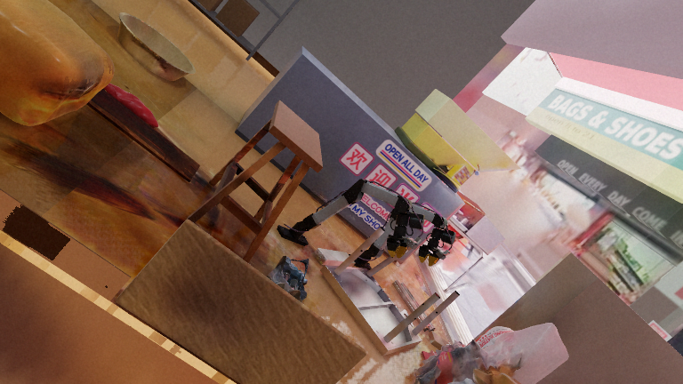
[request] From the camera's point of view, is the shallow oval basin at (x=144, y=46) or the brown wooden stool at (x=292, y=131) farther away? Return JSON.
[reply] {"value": "shallow oval basin"}
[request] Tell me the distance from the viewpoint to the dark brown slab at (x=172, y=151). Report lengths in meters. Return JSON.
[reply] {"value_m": 2.30}
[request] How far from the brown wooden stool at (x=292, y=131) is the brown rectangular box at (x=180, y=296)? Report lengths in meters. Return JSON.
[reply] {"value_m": 0.84}
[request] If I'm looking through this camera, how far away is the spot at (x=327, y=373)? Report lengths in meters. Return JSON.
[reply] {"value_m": 1.46}
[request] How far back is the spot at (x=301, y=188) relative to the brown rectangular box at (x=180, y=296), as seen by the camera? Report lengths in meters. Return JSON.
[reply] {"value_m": 2.06}
